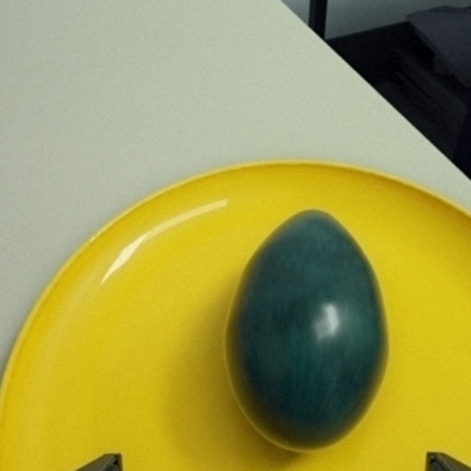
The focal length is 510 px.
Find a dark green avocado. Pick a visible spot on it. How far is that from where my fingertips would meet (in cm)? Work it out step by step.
Where the fingertips would meet: at (274, 462), depth ≈ 10.6 cm
Dark green avocado: at (294, 333), depth ≈ 14.3 cm
Ahead = object depth − fingertip depth = 14.3 − 10.6 = 3.7 cm
Right of the fingertips ≈ 0.6 cm
Down from the fingertips ≈ -1.5 cm
Straight-line distance = √(ahead² + right² + down²) = √(3.7² + 0.6² + (-1.5)²) = 4.0 cm
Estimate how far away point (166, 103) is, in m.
0.329
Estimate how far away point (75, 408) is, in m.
0.177
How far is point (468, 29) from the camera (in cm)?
163.4
